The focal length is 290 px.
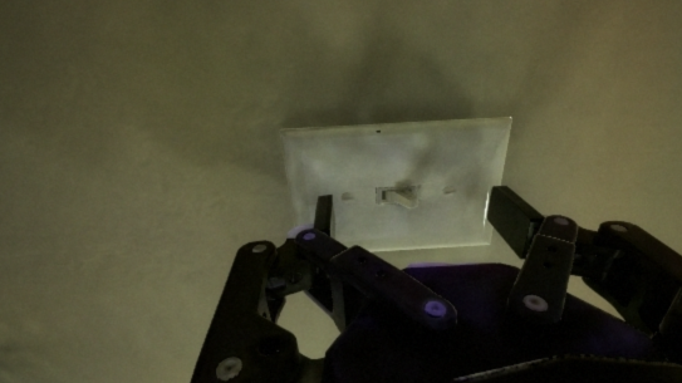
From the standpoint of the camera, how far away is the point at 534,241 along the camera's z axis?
0.093 meters

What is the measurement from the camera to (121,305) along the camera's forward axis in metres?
0.215

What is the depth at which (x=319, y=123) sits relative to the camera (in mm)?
161

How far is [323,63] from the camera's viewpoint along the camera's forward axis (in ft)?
0.490

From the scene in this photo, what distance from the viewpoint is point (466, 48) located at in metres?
0.144

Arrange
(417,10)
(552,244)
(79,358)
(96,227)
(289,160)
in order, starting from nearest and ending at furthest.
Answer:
(552,244), (417,10), (289,160), (96,227), (79,358)

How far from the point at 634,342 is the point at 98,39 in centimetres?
22.8

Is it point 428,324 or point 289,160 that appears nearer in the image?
point 428,324

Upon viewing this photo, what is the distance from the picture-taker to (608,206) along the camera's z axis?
176mm

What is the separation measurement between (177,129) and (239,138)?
32 mm

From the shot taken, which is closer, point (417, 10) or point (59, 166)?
point (417, 10)

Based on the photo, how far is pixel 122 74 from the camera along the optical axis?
15.4cm

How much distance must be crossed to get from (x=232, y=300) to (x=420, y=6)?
146 millimetres

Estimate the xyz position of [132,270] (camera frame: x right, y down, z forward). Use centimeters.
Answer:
(-13.7, 5.3, 20.2)

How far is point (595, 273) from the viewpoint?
107 mm

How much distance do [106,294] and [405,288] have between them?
226 millimetres

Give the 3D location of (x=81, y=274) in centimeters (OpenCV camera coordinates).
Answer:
(-17.1, 5.6, 20.4)
